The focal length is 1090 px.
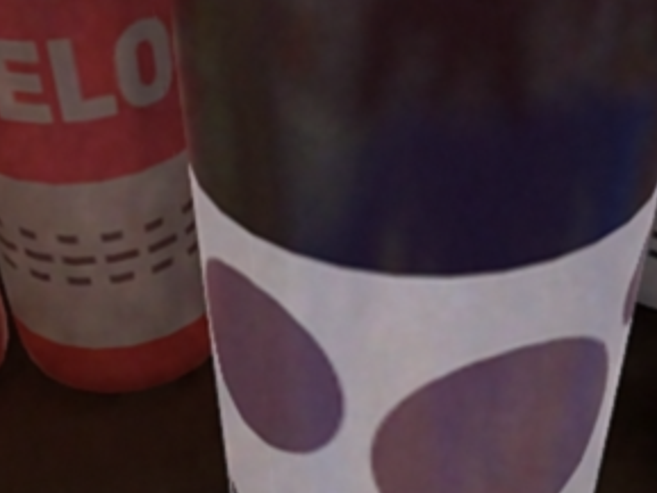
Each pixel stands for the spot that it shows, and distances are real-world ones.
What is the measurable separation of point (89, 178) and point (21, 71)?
2.7 centimetres

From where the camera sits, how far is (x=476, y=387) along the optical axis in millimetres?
137

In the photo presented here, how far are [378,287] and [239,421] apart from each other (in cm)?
4.5

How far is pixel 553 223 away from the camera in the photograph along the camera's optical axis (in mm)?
124

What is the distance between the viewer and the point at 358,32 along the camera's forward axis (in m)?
0.110

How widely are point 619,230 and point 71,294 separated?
0.156 metres

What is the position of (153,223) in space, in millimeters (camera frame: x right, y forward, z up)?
(-40, 249, 5)

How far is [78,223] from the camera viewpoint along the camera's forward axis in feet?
0.796

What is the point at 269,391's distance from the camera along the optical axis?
0.149 m

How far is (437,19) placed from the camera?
0.108 metres

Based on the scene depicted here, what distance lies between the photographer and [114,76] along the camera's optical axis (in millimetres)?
224

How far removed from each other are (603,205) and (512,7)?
0.097 feet

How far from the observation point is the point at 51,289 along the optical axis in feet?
0.840

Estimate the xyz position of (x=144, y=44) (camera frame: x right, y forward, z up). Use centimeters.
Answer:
(-3.7, 22.5, 4.1)

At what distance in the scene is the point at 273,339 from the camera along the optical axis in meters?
0.141

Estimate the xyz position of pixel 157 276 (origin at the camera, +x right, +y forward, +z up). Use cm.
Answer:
(-4.0, 25.7, -0.7)
